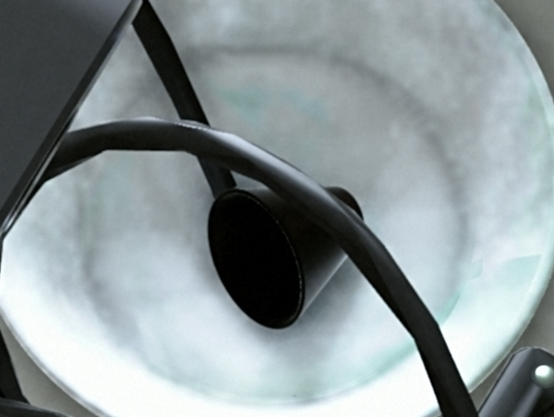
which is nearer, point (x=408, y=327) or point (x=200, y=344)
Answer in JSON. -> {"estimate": "point (x=408, y=327)"}
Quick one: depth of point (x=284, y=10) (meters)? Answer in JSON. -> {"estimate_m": 0.869}
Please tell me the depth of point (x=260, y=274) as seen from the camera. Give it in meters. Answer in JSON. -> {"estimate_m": 0.854}
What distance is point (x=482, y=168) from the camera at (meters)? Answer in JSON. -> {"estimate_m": 0.854}
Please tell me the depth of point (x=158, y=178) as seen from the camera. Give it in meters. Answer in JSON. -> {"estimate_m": 0.863}
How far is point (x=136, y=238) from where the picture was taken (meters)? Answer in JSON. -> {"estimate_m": 0.858}
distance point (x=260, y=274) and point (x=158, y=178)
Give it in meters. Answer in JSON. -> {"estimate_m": 0.035}
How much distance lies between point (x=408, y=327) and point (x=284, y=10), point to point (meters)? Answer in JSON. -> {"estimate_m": 0.263}
